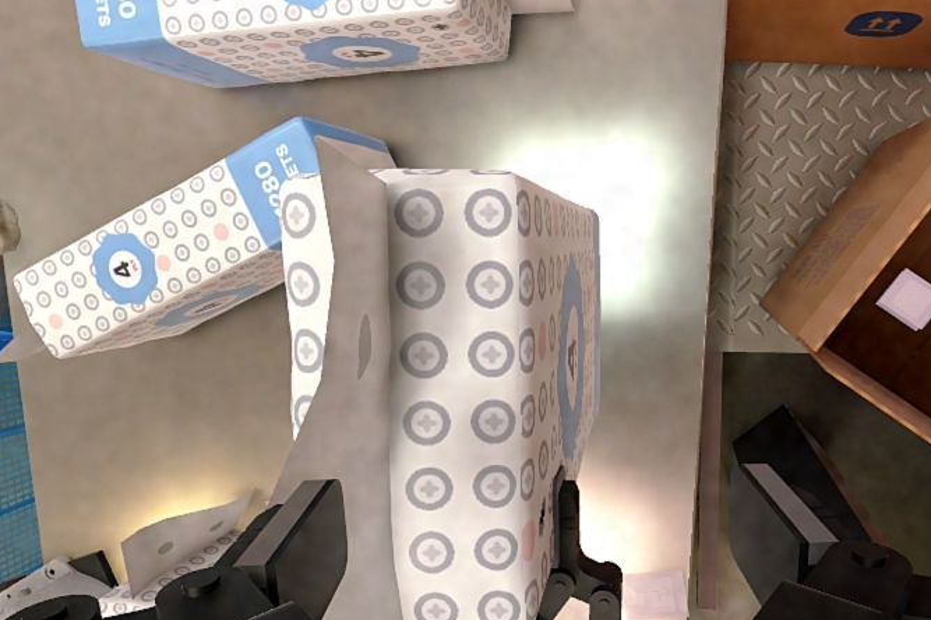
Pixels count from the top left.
* **fingertip proximity winner pixel (330, 214) vs pixel (582, 594):** pixel (330, 214)
* **left-right and up-down from the gripper's centerline to pixel (398, 180):** left by 1.6 in, up by 2.9 in
* **pixel (398, 180) depth from viewpoint:** 7.8 in
